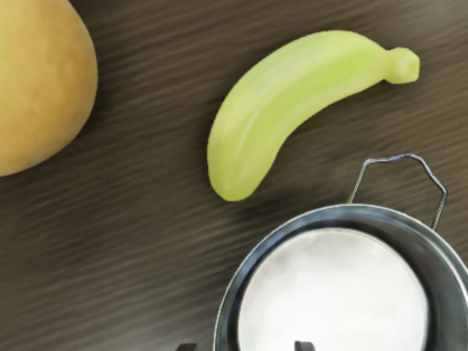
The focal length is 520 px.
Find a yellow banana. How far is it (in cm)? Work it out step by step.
Position in the image: (250, 155)
Opposite edges: (207, 160), (377, 43)
Apparent size = √((377 - 207)² + (160 - 43)²) = 206 px
Actual size ≈ 7.7 cm
Distance = focal length × actual size / apparent size = 520 × 7.7 / 206 = 19.4 cm
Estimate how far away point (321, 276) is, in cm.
21.1
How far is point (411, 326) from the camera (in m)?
0.22
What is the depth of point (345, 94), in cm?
19.4
